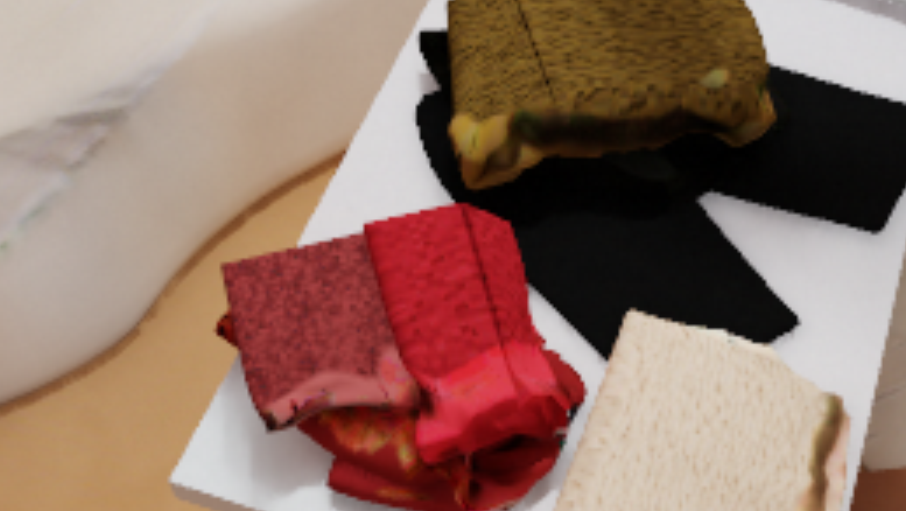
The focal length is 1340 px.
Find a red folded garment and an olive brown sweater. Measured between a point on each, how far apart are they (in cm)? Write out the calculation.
Red folded garment: at (407, 299), depth ≈ 122.9 cm
Olive brown sweater: at (606, 54), depth ≈ 137.3 cm
Difference in the image plane ≈ 32.9 cm
Depth difference = 137.3 - 122.9 = 14.4 cm
Straight-line distance = √(difference in the image plane² + depth difference²) = √(32.9² + 14.4²) = 35.9 cm
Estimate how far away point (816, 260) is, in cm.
136.8
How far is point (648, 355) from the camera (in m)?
1.236
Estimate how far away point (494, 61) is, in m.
1.383
